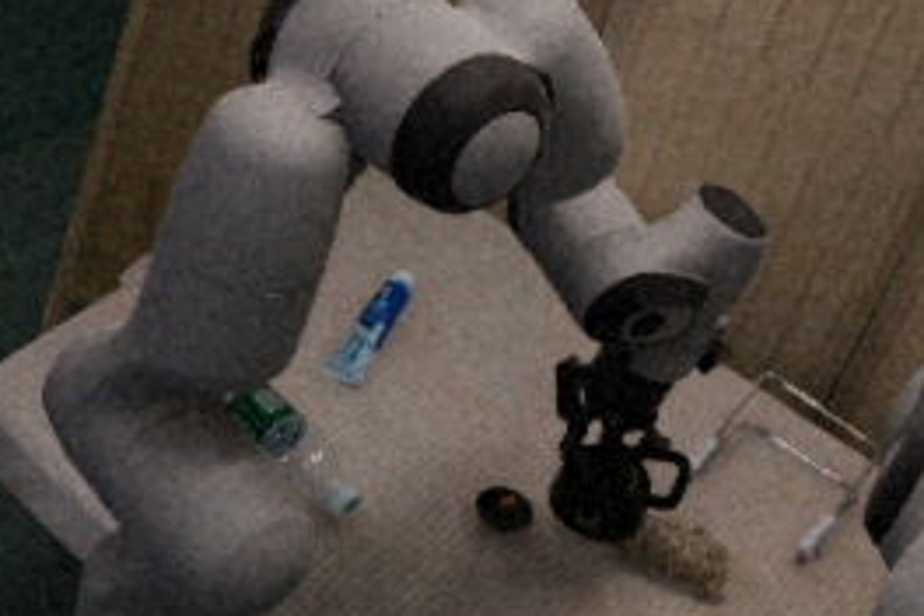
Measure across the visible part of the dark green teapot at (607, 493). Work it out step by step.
Real size ≈ 12.8 cm
Edges: (549, 491), (681, 497)
Size in the image = sqrt((681 - 549)^2 + (497 - 491)^2) = 132 px
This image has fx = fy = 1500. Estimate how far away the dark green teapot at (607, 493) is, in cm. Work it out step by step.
Depth = focal length * real size / size in the image = 1500 * 12.8 / 132 = 145.5 cm
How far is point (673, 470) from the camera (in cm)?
167.5
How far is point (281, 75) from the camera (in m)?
0.95
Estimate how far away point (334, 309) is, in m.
1.79
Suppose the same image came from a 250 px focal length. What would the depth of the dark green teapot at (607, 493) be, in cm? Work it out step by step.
Depth = focal length * real size / size in the image = 250 * 12.8 / 132 = 24.2 cm
